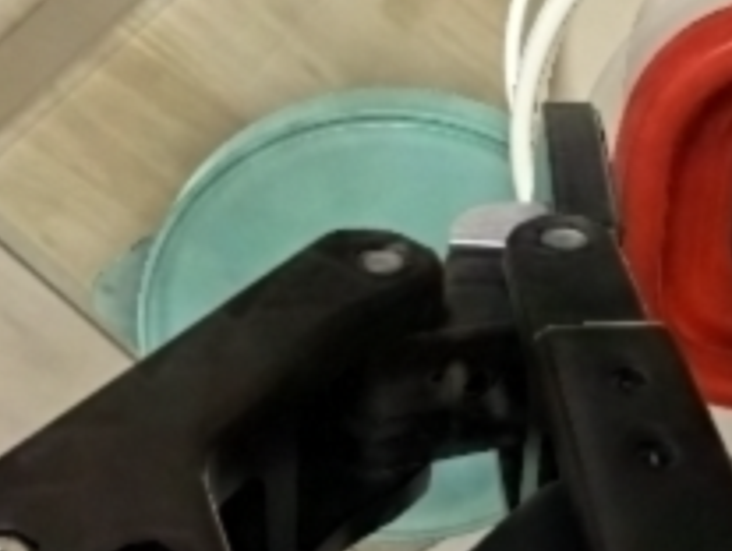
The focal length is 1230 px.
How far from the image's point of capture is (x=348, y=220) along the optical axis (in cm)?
26.7

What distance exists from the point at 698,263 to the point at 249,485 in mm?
100

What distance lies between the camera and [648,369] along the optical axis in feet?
0.314

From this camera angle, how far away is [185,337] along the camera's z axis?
0.353 ft

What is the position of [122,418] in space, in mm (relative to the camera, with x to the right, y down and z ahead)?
(-18, 11, 98)

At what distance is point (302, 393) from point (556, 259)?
1.14 inches

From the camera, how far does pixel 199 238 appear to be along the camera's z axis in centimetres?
27.2

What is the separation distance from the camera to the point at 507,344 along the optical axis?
0.121 meters

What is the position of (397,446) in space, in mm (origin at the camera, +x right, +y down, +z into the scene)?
(3, 17, 123)

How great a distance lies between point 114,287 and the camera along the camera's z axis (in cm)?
29.3

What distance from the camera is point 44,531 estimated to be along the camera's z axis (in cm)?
8.7

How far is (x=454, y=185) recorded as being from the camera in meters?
0.261

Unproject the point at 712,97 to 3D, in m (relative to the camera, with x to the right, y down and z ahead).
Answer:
(0.050, -0.025, 0.171)

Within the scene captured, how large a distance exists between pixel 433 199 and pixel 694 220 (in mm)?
90

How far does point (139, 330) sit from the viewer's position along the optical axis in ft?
0.935
